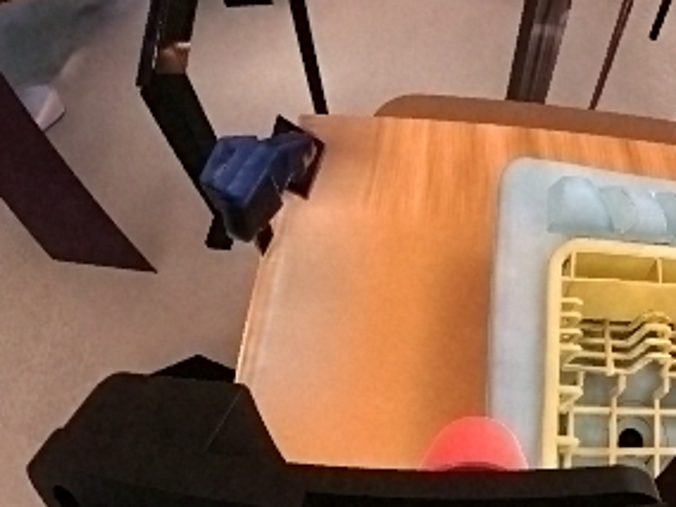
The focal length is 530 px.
I'd like the distance from the camera to the yellow dish rack @ (620, 284).
24.4 centimeters
What's the camera's distance to the dark blue clamp @ (253, 179)?
33.1 centimeters
distance from camera to the spot at pixel (641, 234)?
25.5 centimeters
Work out how far the spot at pixel (543, 465) is from the camera's viewpoint.
21.0 centimeters
Report the depth value at the spot at pixel (141, 417).
5.1 centimeters
